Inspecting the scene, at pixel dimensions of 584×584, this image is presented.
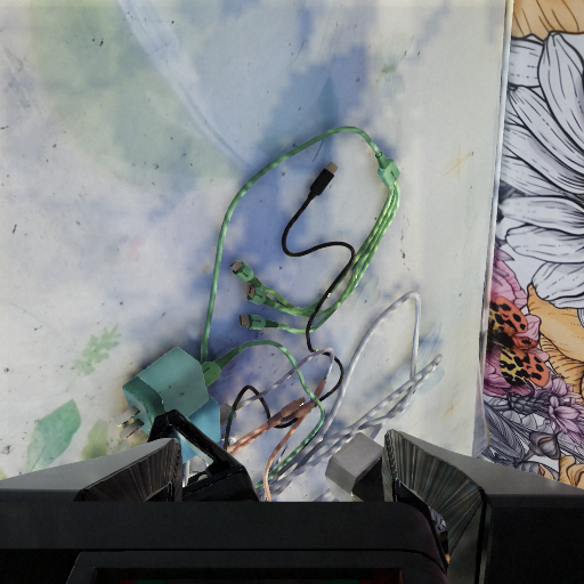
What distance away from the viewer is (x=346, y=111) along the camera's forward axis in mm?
452

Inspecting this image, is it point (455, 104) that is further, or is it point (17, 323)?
point (455, 104)

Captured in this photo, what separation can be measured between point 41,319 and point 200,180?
0.12 metres

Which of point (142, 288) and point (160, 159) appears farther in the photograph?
point (142, 288)

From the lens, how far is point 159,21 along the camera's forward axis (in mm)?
328

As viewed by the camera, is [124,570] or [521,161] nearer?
[124,570]

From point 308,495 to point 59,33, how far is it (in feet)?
1.69

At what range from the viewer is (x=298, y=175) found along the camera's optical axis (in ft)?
1.47

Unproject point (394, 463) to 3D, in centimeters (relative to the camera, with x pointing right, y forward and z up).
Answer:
(2.4, 16.0, -4.1)

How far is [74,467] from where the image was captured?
12.0 cm

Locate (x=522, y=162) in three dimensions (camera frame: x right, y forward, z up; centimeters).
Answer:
(22.4, 65.5, 12.5)

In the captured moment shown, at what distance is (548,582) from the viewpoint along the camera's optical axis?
97 mm

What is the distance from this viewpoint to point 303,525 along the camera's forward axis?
8.9 centimetres

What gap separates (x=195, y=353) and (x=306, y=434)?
19.9 centimetres

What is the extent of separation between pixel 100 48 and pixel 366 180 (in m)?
0.24

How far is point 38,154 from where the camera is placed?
1.041 feet

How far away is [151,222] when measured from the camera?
382mm
